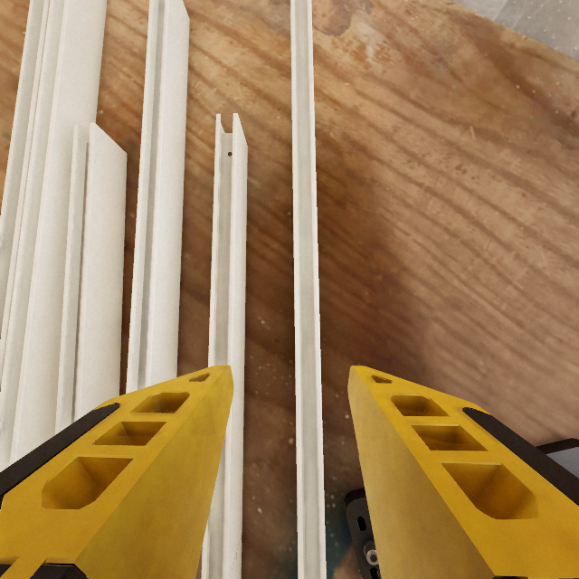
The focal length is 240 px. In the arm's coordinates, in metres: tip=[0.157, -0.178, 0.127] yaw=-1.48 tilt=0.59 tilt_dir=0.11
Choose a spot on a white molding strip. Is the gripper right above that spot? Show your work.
White molding strip: pixel (303, 189)
Where the gripper would land: (295, 343)
Error right in the picture ~ 0.008 m
Error up in the picture ~ 0.130 m
Picture right, in the arm's axes = (cos(yaw), sin(yaw)) = (cos(-1.48), sin(-1.48)) = (0.091, -0.996)
Picture up, in the arm's axes = (-sin(yaw), cos(yaw)) = (0.996, 0.091)
Move = error right * picture right + error up * picture up = 0.008 * (0.091, -0.996) + 0.130 * (0.996, 0.091) = (0.130, 0.004) m
Target = tip + move = (0.157, -0.178) + (0.130, 0.004) = (0.287, -0.174) m
Distance to move = sqrt(0.130**2 + 0.004**2) = 0.130 m
Lined up (within 0.02 m)? 0.130 >= 0.02, so no
